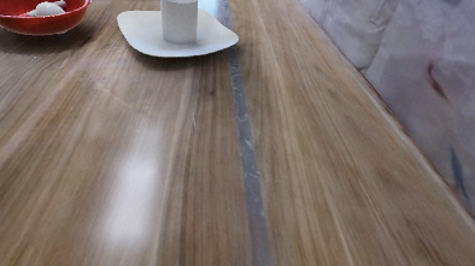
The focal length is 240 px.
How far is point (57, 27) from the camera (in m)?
0.402
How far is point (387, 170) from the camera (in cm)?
30.3
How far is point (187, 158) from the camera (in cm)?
27.4
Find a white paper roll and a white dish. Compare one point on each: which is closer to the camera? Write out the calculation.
White paper roll: pixel (177, 15), depth ≈ 42.9 cm
White dish: pixel (217, 36), depth ≈ 50.9 cm
Depths: 42.9 < 50.9
Answer: white paper roll
